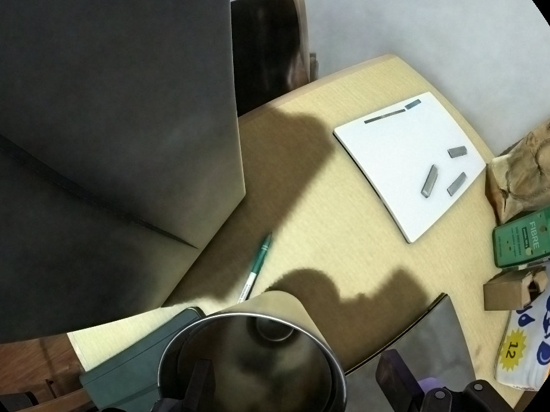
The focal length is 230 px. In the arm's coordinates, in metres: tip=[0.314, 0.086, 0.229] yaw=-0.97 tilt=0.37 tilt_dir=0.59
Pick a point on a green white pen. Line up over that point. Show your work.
Green white pen: pixel (259, 258)
Going straight down, the gripper lands at: (280, 320)
Offset right in the picture ≈ -0.024 m
Offset up in the picture ≈ 0.073 m
Picture right, in the arm's axes = (cos(yaw), sin(yaw)) = (cos(-0.97), sin(-0.97)) = (0.565, -0.825)
Picture up, in the arm's axes = (-sin(yaw), cos(yaw)) = (0.825, 0.565)
Move = offset right × picture right + offset up × picture up = -0.024 × (0.565, -0.825) + 0.073 × (0.825, 0.565) = (0.047, 0.061) m
Target = tip + move = (0.314, 0.086) + (0.047, 0.061) = (0.361, 0.147) m
Distance to move = √(0.047² + 0.061²) = 0.077 m
Lined up before moving (within 0.02 m)? 0.077 ≥ 0.02, so no
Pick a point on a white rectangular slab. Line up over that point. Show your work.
White rectangular slab: pixel (409, 158)
Going straight down, the gripper lands at: (280, 320)
Offset right in the picture ≈ 0.211 m
Offset up in the picture ≈ 0.216 m
Picture right, in the arm's axes = (cos(yaw), sin(yaw)) = (cos(-0.97), sin(-0.97)) = (0.565, -0.825)
Picture up, in the arm's axes = (-sin(yaw), cos(yaw)) = (0.825, 0.565)
Move = offset right × picture right + offset up × picture up = 0.211 × (0.565, -0.825) + 0.216 × (0.825, 0.565) = (0.297, -0.052) m
Target = tip + move = (0.314, 0.086) + (0.297, -0.052) = (0.611, 0.034) m
Distance to move = √(0.297² + (-0.052)²) = 0.302 m
Lined up before moving (within 0.02 m)? 0.302 ≥ 0.02, so no
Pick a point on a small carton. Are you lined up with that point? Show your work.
Small carton: pixel (504, 299)
Going straight down, the gripper lands at: (280, 320)
Offset right in the picture ≈ 0.356 m
Offset up in the picture ≈ -0.033 m, ignoring height (the point only appears above the landing spot because of the viewpoint)
Picture right, in the arm's axes = (cos(yaw), sin(yaw)) = (cos(-0.97), sin(-0.97)) = (0.565, -0.825)
Picture up, in the arm's axes = (-sin(yaw), cos(yaw)) = (0.825, 0.565)
Move = offset right × picture right + offset up × picture up = 0.356 × (0.565, -0.825) + (-0.033) × (0.825, 0.565) = (0.174, -0.312) m
Target = tip + move = (0.314, 0.086) + (0.174, -0.312) = (0.488, -0.226) m
Distance to move = √(0.174² + (-0.312)²) = 0.357 m
Lined up (within 0.02 m)? 0.357 ≥ 0.02, so no
